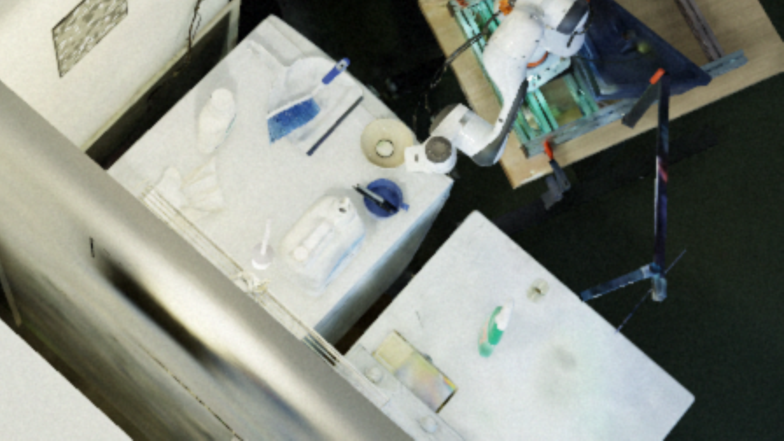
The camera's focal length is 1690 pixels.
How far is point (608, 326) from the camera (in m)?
4.495
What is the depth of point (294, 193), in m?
4.518
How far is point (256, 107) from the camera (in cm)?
460.6
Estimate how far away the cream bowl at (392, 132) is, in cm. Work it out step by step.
Actual size ≈ 13.4 cm
Opposite edges: (375, 165), (395, 120)
Size in pixels = √((395 - 375)² + (165 - 120)²) = 49 px
Distance from the camera = focal length · actual size / size in pixels = 1690 · 13.4 / 49 = 462.2 cm
